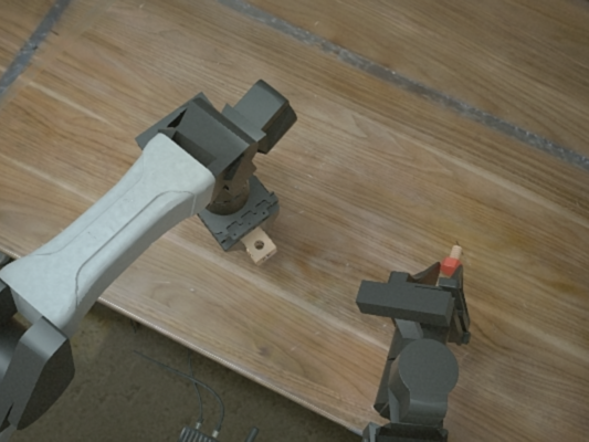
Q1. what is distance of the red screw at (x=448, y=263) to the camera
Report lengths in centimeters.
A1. 87.2 cm

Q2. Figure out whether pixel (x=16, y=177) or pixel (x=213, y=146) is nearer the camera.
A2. Pixel (x=213, y=146)

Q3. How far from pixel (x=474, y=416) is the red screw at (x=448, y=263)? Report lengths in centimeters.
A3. 21.2 cm

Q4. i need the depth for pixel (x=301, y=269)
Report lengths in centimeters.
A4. 97.2 cm

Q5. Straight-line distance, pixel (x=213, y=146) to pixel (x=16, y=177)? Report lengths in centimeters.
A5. 45.1 cm

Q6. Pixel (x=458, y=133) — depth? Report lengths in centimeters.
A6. 104.9 cm

